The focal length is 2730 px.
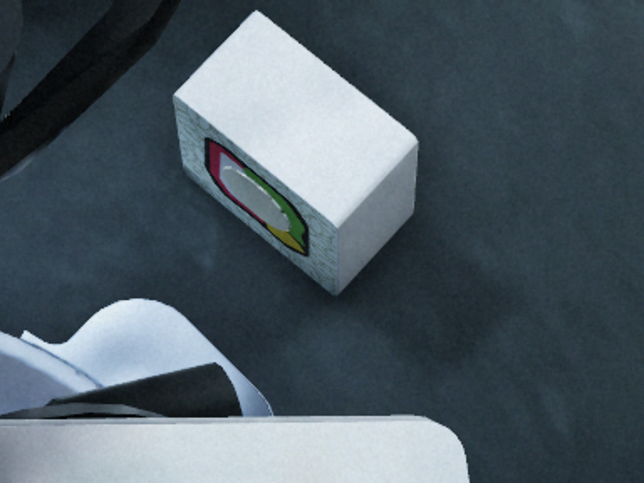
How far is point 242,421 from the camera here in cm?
29.3

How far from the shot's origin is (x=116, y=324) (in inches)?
17.11

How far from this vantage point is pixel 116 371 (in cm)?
43.1

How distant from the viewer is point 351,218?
0.461m

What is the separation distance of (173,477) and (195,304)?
20.2 cm

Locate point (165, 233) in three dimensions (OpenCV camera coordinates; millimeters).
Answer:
(-28, -1, 496)

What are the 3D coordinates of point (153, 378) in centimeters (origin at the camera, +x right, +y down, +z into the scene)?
(-2.1, 1.7, 33.5)

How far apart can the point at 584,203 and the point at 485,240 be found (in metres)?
0.020

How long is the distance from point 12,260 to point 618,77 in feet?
0.382

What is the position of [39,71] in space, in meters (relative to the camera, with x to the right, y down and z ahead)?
(-0.053, -0.032, 0.507)

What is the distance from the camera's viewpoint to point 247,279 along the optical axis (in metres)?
0.493

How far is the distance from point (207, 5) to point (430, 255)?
0.065 meters

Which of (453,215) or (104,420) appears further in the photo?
(453,215)

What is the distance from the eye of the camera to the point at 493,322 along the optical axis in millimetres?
490

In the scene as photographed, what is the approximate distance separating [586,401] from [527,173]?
0.045m

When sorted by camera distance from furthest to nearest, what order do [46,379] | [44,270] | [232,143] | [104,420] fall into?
[44,270]
[232,143]
[46,379]
[104,420]

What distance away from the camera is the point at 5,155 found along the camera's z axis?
25.1 cm

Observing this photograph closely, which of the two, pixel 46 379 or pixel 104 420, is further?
pixel 46 379

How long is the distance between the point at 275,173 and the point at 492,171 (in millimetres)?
56

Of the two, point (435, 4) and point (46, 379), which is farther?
point (435, 4)

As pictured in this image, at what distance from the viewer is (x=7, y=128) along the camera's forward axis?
0.252 meters

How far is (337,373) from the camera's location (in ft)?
1.597

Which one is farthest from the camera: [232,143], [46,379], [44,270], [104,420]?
[44,270]
